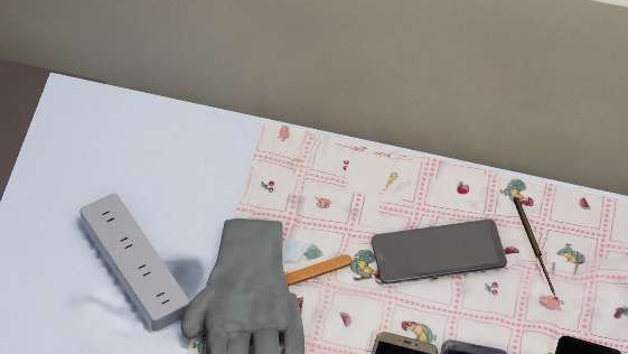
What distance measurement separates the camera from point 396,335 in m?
2.06

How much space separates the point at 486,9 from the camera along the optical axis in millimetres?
2010

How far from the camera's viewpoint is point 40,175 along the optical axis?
2.20 metres

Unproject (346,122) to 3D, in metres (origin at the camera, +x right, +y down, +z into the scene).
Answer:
(0.042, -0.070, 2.238)

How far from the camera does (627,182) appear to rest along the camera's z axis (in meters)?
2.19

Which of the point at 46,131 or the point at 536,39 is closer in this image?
the point at 536,39

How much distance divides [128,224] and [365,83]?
0.34 metres

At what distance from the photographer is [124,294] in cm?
209.7

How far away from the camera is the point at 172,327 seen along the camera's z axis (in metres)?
2.07

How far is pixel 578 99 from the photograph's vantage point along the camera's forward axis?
209.2cm

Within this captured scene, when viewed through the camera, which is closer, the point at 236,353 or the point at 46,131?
the point at 236,353

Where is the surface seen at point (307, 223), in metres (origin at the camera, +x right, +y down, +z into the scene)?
(-0.008, 0.058, 2.160)

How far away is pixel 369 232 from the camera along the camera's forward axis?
7.067ft

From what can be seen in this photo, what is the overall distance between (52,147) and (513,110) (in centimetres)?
58.7

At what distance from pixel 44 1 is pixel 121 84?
0.16 meters

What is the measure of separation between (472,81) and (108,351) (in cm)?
54.4
